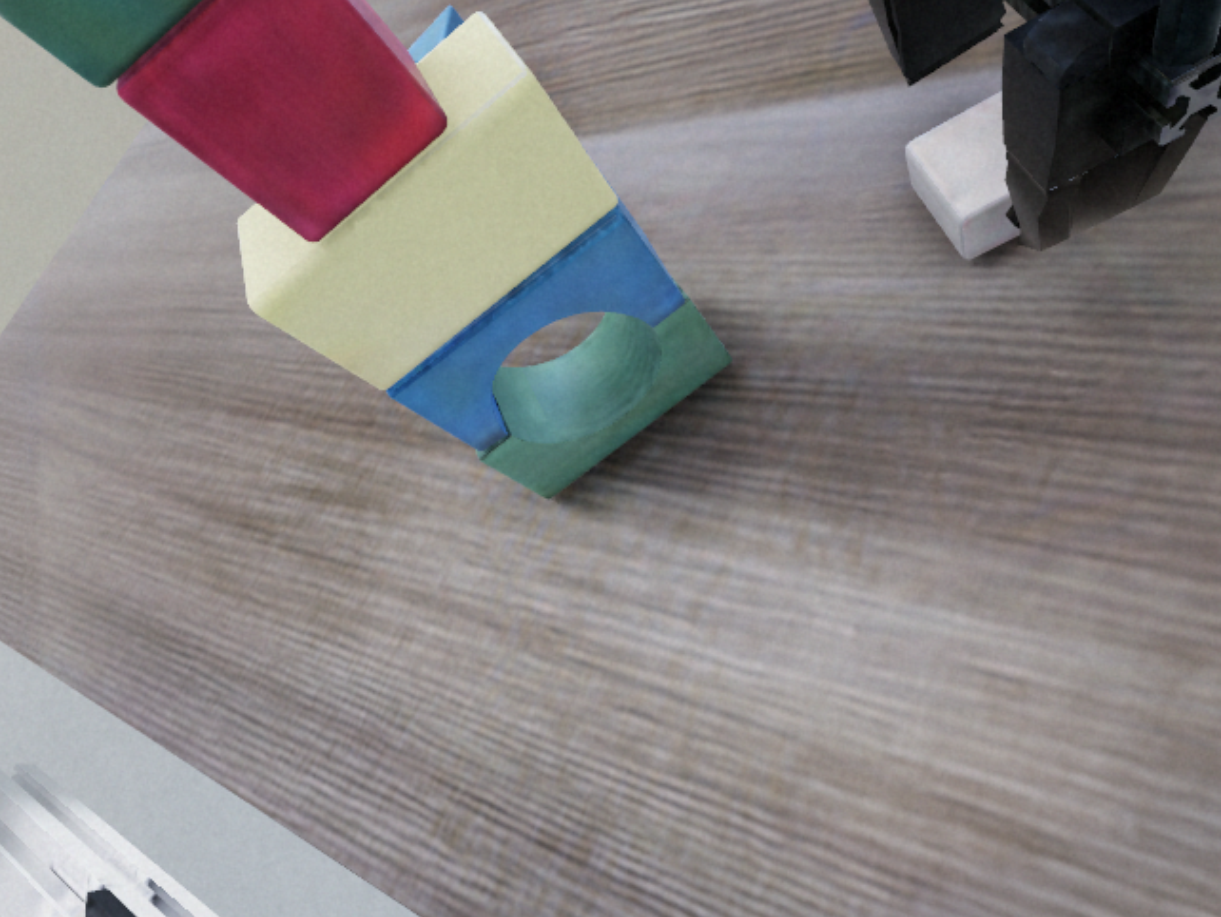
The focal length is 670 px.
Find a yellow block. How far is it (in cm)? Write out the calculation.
Location: (409, 293)
Endpoints: (276, 326), (553, 103)
Size in the image = √((553 − 276)² + (326 − 103)²) = 356 px
Actual size ≈ 5.9 cm
Distance = focal length × actual size ÷ size in the image = 670 × 5.9 ÷ 356 = 11.1 cm
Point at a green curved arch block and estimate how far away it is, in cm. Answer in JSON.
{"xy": [609, 392], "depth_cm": 17.5}
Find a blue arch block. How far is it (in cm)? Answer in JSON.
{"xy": [451, 392], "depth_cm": 14.0}
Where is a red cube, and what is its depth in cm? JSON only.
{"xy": [286, 39], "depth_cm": 8.6}
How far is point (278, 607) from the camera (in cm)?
21.0
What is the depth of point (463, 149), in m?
0.106
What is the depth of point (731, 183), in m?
0.203
